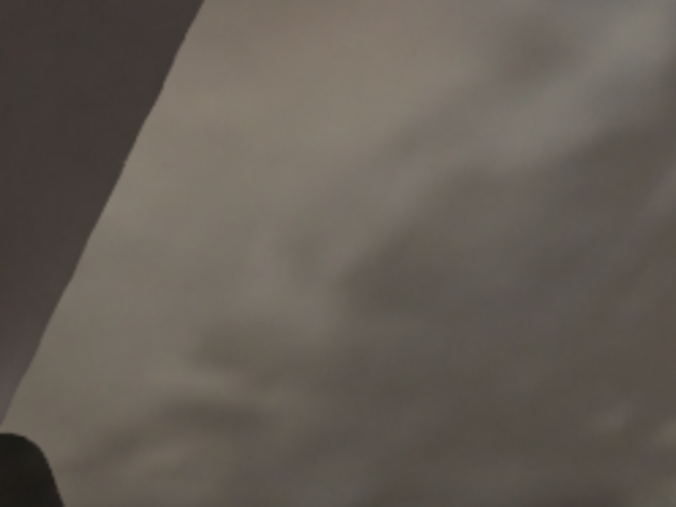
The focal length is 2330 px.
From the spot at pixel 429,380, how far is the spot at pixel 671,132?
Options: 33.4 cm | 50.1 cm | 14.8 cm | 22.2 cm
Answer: 14.8 cm
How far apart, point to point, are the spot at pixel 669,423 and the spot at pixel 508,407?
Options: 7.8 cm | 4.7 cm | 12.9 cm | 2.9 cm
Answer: 7.8 cm
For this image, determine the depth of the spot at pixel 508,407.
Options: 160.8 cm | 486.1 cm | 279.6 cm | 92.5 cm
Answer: 92.5 cm
